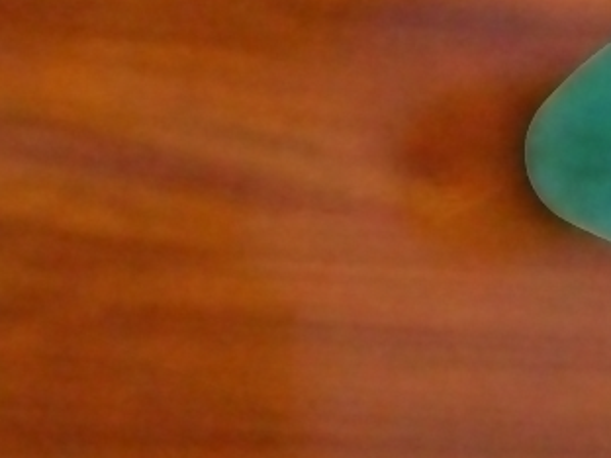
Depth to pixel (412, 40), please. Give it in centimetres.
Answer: 18
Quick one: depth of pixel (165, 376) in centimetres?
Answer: 17
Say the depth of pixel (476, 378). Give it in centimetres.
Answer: 18
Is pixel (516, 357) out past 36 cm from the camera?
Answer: No
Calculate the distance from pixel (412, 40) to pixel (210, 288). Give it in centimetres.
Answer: 5
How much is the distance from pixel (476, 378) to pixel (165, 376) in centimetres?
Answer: 5
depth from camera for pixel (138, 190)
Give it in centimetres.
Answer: 17
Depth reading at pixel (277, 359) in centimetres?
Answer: 17
